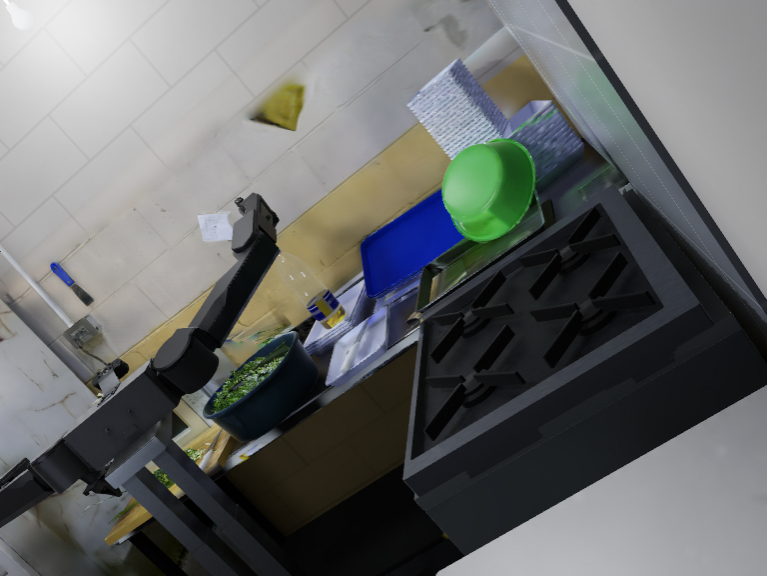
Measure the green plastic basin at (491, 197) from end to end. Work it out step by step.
Actual size ≈ 27.9 cm
Endpoints: (447, 210), (535, 167)
Apparent size = √((535 - 447)² + (210 - 167)²) = 98 px
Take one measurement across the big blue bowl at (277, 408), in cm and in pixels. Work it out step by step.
Actual size ≈ 33.9 cm
Endpoints: (224, 430), (305, 350)
Apparent size = √((305 - 224)² + (430 - 350)²) = 114 px
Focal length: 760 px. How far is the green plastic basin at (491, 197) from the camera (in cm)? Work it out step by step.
Depth = focal length × actual size / apparent size = 760 × 27.9 / 98 = 216.4 cm
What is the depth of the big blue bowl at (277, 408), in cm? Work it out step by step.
Depth = focal length × actual size / apparent size = 760 × 33.9 / 114 = 226.0 cm
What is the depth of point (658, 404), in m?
1.278
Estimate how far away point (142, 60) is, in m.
2.529
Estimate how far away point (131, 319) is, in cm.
288.4
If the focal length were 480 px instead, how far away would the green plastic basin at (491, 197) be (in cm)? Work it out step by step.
Depth = focal length × actual size / apparent size = 480 × 27.9 / 98 = 136.7 cm
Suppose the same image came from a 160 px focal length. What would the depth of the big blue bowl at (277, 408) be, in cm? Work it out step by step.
Depth = focal length × actual size / apparent size = 160 × 33.9 / 114 = 47.6 cm
